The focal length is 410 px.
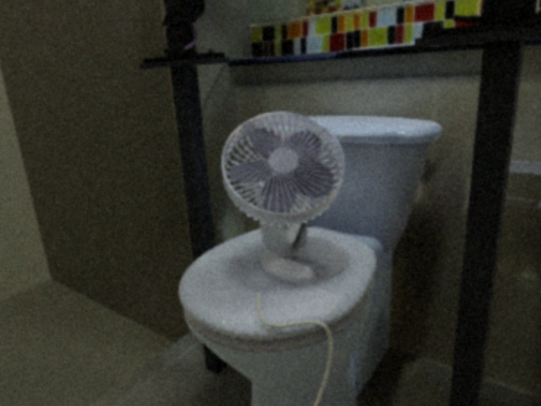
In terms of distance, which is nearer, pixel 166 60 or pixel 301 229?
pixel 301 229

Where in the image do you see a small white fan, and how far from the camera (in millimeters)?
[283,182], 695 millimeters

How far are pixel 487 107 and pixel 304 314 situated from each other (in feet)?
1.32

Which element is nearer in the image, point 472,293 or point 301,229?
point 472,293

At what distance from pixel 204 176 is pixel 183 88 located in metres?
0.21

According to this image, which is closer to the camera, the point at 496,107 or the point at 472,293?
the point at 496,107

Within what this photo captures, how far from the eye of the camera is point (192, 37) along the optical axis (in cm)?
87.4

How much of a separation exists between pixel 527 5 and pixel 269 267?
0.56 meters

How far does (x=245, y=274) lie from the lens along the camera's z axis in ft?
2.60

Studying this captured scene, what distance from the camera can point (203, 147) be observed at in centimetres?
96.3

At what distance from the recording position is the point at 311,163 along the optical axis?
71.6cm

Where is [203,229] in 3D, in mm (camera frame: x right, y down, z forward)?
(-167, 65, 1006)

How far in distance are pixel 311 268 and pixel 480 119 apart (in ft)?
1.20

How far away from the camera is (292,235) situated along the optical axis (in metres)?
0.80

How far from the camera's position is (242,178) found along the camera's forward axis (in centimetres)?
70.7

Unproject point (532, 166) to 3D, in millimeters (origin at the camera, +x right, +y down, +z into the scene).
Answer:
(514, -73, 832)

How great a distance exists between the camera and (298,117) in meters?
0.77

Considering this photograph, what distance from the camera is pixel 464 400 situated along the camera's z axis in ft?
2.40
